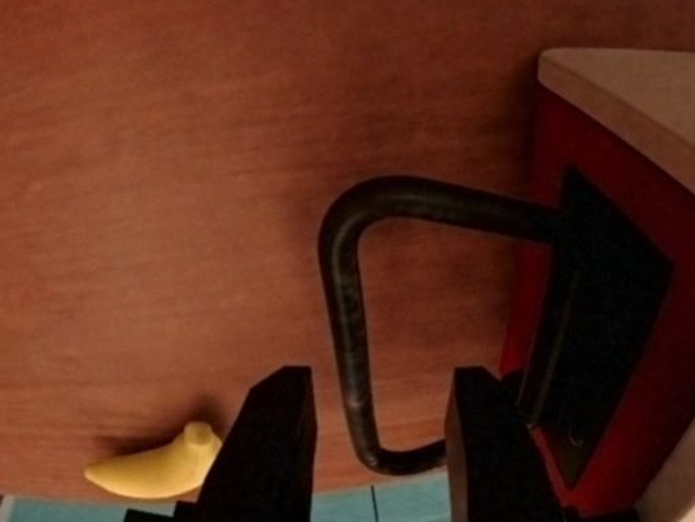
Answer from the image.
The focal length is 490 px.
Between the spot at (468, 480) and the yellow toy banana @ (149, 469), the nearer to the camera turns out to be the spot at (468, 480).
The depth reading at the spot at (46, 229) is 13.3 cm.
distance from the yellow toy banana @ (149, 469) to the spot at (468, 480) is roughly 15.6 cm
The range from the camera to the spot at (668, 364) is 7.8 cm.
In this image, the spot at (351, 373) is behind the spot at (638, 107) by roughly 4.0 cm.
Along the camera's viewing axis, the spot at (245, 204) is 13.5 cm out.
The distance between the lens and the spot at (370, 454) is 13.6 cm.
